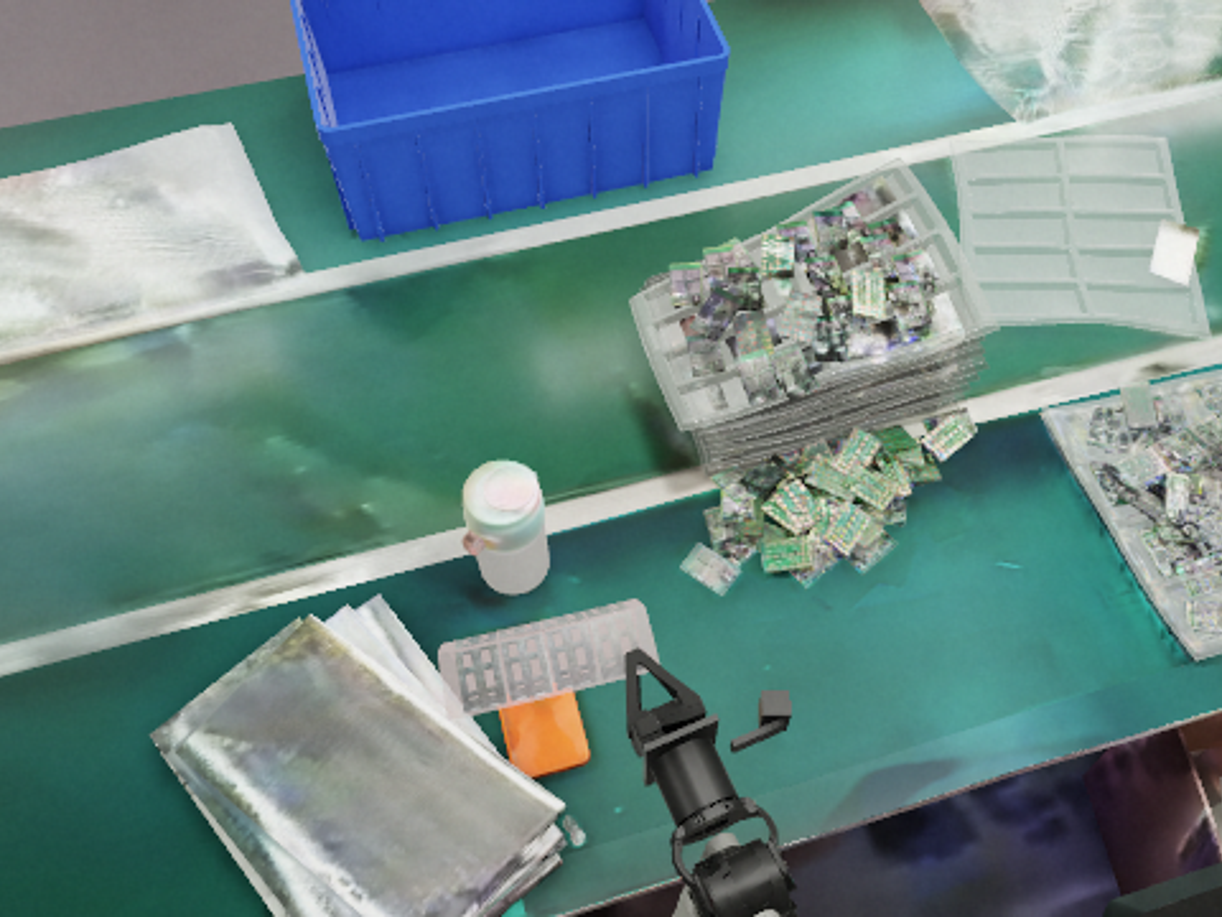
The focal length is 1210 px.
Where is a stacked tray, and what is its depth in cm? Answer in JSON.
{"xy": [813, 294], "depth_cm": 153.3}
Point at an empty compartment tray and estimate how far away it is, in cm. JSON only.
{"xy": [1095, 238], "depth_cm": 179.8}
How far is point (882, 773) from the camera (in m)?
1.354
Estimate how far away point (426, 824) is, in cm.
126.8
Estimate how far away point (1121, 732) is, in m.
1.385
